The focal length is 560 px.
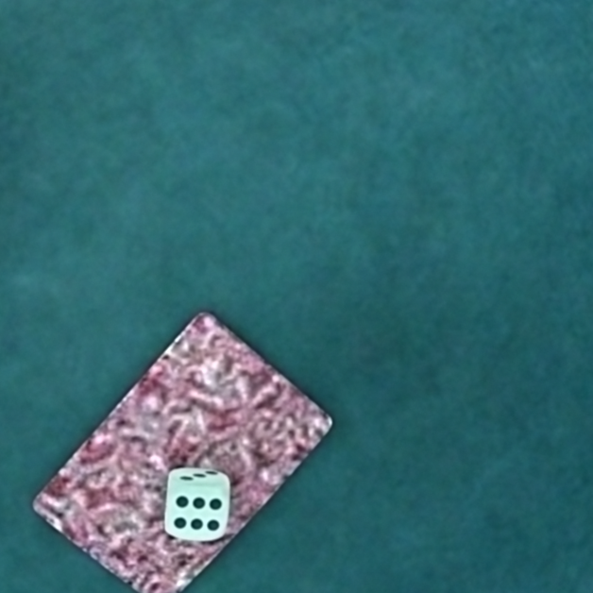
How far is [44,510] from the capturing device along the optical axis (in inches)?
6.05

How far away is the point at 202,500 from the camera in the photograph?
14.8 centimetres

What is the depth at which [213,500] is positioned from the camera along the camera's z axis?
14.8 centimetres

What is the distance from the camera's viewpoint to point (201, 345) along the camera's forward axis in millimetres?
166

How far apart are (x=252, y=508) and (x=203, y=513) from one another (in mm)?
25

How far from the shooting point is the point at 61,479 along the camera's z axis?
0.510ft

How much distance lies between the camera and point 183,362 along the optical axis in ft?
0.539

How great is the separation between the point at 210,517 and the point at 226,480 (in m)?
0.012

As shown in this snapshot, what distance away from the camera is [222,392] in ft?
0.547

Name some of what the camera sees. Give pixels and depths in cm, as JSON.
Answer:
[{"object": "pink card", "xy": [216, 395], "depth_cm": 16.6}, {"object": "white die", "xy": [190, 508], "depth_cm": 14.7}]

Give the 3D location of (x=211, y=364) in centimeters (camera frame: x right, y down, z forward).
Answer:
(-2.5, 2.1, 16.6)

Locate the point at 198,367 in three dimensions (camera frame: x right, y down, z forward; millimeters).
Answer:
(-29, 21, 165)

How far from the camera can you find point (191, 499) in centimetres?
14.7
